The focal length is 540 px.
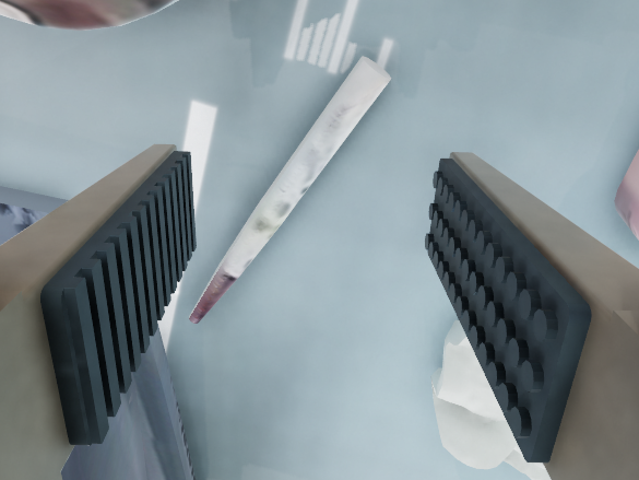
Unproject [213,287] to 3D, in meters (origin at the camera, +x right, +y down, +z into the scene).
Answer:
(-0.034, 0.015, 0.170)

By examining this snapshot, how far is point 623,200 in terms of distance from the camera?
5.83 inches

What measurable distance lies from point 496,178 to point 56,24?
77 mm

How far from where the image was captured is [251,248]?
161 mm

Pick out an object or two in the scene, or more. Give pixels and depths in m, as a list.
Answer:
- white pen knife (294, 173): 0.147 m

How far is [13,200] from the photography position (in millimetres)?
158

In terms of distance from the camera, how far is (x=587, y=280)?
0.173ft

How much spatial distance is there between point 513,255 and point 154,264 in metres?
0.047

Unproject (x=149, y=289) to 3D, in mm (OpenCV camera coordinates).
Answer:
(-23, 7, 72)

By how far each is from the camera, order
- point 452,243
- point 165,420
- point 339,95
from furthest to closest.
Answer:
1. point 165,420
2. point 339,95
3. point 452,243

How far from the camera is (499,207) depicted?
0.241ft

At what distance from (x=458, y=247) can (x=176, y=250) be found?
4.5cm

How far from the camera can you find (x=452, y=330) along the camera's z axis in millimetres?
172

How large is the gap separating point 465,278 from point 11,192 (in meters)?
0.144

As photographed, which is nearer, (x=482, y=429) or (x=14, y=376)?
(x=14, y=376)

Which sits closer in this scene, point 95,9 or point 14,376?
point 14,376

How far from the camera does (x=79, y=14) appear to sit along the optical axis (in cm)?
8.8

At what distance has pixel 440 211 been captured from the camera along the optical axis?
0.096 meters
